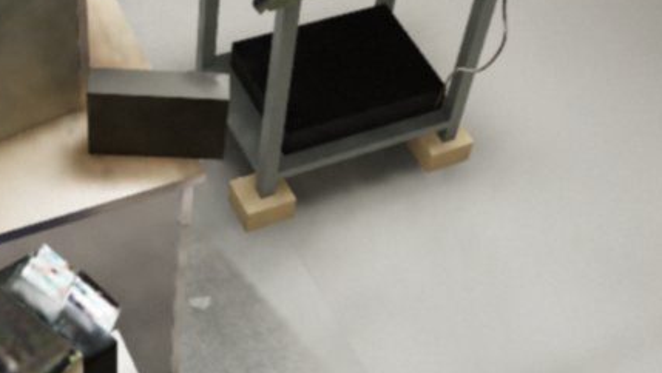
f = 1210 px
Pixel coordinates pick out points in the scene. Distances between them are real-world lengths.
Q: how far pixel x=486, y=352 from pixel x=381, y=90
A: 0.74 m
Q: Next, the distance between pixel x=366, y=150 and pixel x=331, y=42.
A: 0.33 m
Q: Compute the depth of pixel x=381, y=90 in camera coordinates.
A: 3.22 m
Q: Between pixel x=449, y=159 and pixel x=3, y=339, what's the distance?
A: 2.05 m
Q: How much distance separates the camera from pixel x=3, y=339?
A: 1.51 m
